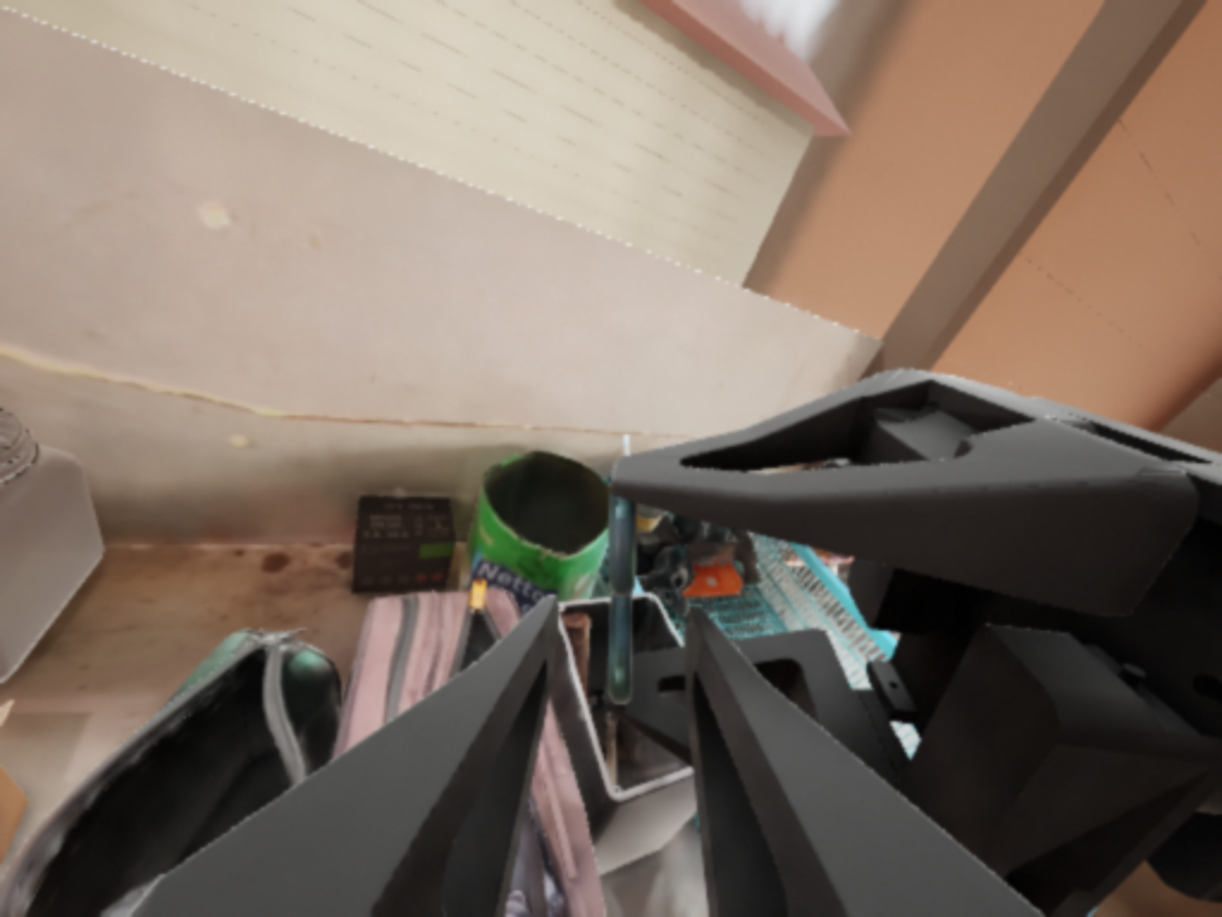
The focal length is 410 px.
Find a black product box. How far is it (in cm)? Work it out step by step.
Location: (411, 528)
Opposite edges: (402, 589), (405, 497)
Apparent size = sqrt((405 - 402)**2 + (589 - 497)**2) = 92 px
Actual size ~ 10.1 cm
Depth = focal length * actual size / apparent size = 410 * 10.1 / 92 = 45.0 cm
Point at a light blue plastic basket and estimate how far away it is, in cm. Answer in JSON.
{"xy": [760, 600], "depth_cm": 64.0}
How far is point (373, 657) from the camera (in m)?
0.257
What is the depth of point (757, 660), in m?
0.130
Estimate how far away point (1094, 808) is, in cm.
7.1
